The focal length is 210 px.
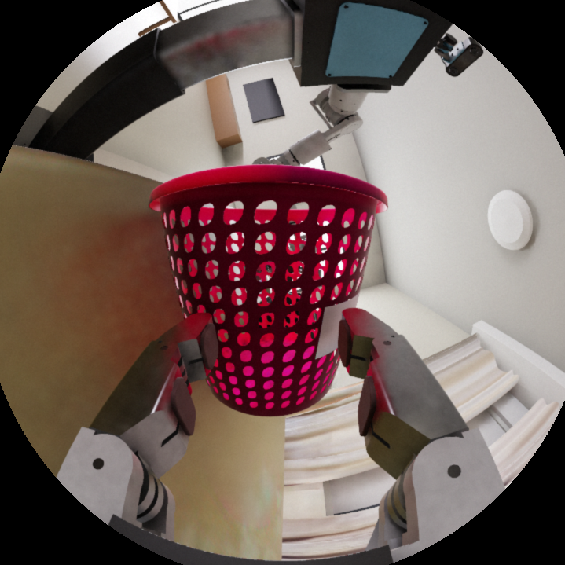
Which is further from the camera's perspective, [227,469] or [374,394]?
[227,469]

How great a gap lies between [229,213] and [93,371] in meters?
0.31

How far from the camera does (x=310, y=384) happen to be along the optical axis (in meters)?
0.20

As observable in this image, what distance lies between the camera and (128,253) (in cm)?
18.5

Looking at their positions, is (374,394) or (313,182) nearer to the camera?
(374,394)

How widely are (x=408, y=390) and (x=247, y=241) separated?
12.6cm

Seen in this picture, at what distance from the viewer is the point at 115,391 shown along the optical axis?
0.212 ft

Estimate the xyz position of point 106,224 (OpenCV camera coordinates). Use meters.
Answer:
(-0.177, -0.057, 0.153)

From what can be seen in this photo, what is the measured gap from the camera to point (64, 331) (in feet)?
0.30

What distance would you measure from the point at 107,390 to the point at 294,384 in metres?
0.18

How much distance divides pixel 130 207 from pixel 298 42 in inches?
15.43

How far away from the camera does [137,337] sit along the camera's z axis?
17.5 centimetres

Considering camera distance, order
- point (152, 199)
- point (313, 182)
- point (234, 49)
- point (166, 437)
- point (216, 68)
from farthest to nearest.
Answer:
point (216, 68)
point (234, 49)
point (152, 199)
point (313, 182)
point (166, 437)

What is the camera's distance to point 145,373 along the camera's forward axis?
0.268 feet

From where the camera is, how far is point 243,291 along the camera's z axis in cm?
37.5

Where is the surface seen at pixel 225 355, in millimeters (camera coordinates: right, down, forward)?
(-97, 125, 336)

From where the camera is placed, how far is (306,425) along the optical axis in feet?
4.50

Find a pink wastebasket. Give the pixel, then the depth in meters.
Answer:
(276,379), 0.187 meters
